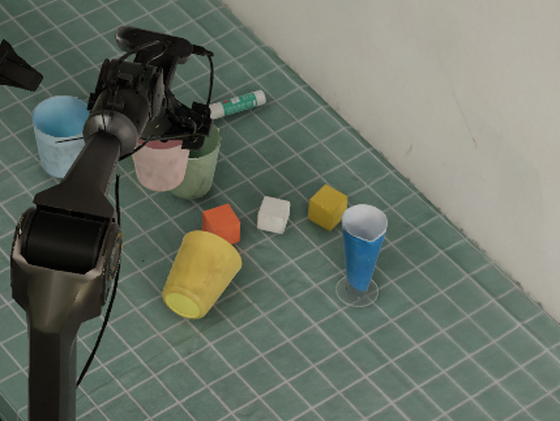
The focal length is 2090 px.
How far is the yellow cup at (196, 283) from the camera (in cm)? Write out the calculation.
Real size ~ 10.4 cm
Endpoints: (180, 316), (220, 236)
Size in pixels = sqrt((220 - 180)**2 + (316 - 236)**2) = 89 px
Depth = focal length * real size / size in pixels = 2090 * 10.4 / 89 = 244.2 cm
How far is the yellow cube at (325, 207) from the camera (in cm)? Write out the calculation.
Real size ~ 4.8 cm
Endpoints: (317, 223), (336, 189)
Size in pixels = sqrt((336 - 317)**2 + (223 - 189)**2) = 39 px
Depth = focal length * real size / size in pixels = 2090 * 4.8 / 39 = 257.2 cm
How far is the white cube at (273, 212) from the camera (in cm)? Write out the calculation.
Real size ~ 4.1 cm
Endpoints: (269, 231), (277, 198)
Size in pixels = sqrt((277 - 269)**2 + (231 - 198)**2) = 34 px
Depth = focal length * real size / size in pixels = 2090 * 4.1 / 34 = 252.0 cm
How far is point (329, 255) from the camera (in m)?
2.543
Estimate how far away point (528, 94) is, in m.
2.360
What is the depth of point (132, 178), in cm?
262.0
